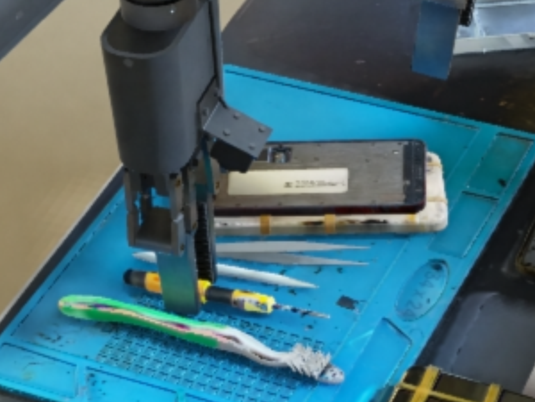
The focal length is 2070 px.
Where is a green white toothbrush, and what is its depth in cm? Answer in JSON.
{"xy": [207, 329], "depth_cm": 120.3}
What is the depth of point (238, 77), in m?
1.423
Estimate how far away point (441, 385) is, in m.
1.147
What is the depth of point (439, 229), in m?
1.269
